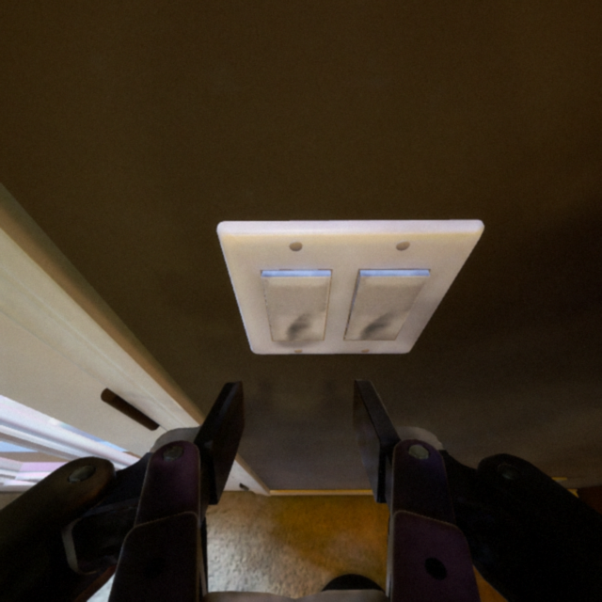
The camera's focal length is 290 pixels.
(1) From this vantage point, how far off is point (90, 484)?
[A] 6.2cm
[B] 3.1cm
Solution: A
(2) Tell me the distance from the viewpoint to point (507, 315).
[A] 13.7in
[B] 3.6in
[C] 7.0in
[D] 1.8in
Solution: C
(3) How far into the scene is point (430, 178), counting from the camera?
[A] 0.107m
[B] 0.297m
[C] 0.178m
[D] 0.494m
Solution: A
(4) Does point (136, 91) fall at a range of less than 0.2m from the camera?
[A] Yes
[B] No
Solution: A
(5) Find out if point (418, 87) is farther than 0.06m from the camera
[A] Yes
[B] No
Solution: A
